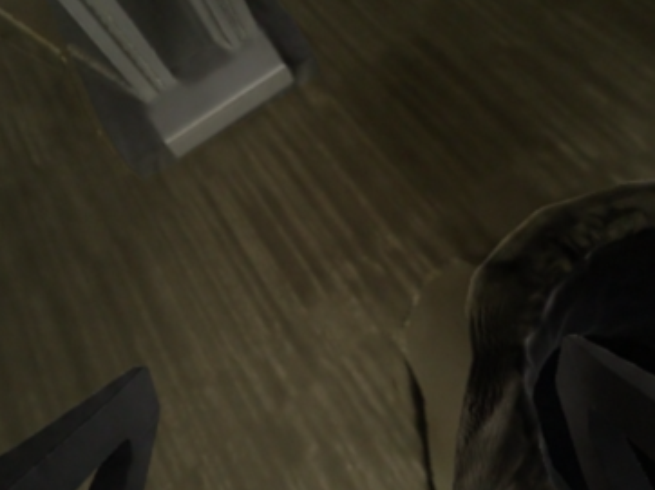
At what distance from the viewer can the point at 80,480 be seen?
0.09 meters

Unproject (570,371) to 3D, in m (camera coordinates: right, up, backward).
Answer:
(0.050, -0.026, -0.106)

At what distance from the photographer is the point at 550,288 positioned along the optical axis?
1.028 feet

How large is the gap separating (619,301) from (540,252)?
12.8 centimetres

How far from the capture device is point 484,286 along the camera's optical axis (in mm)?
330

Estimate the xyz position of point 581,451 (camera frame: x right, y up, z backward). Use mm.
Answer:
(51, -41, -103)

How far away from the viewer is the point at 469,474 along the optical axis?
290 mm

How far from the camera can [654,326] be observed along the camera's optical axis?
41.2 cm

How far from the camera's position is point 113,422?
98 mm

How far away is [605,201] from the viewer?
32.4 cm

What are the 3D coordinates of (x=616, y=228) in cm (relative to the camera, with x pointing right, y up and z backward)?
(17.9, 1.1, -31.2)

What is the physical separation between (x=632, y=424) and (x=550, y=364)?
1.438ft

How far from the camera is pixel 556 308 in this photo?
33.8 centimetres

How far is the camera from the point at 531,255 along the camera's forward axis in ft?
1.04
